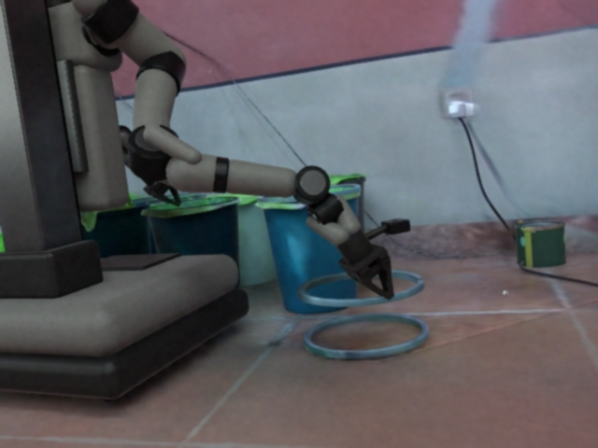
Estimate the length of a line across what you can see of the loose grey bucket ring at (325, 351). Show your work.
Actual size: about 25.3 cm
Edges: (303, 340), (428, 331)
Size in pixels = sqrt((428 - 303)^2 + (340 - 331)^2) = 125 px
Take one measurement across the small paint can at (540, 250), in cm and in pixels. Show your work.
Actual size: about 10.6 cm
Edges: (540, 230), (541, 267)
Size in pixels = sqrt((541 - 540)^2 + (267 - 230)^2) = 37 px
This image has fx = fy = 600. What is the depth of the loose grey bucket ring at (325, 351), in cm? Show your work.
Depth = focal length * actual size / size in pixels = 600 * 25.3 / 125 = 121.4 cm
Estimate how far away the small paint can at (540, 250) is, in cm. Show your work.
Depth = focal length * actual size / size in pixels = 600 * 10.6 / 37 = 171.9 cm
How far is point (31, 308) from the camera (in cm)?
104.4
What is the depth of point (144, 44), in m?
1.16
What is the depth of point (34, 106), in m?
1.09
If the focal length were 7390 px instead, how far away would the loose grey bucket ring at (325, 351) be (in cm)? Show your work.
Depth = focal length * actual size / size in pixels = 7390 * 25.3 / 125 = 1495.7 cm
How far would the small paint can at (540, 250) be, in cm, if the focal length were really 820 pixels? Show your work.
Depth = focal length * actual size / size in pixels = 820 * 10.6 / 37 = 234.9 cm
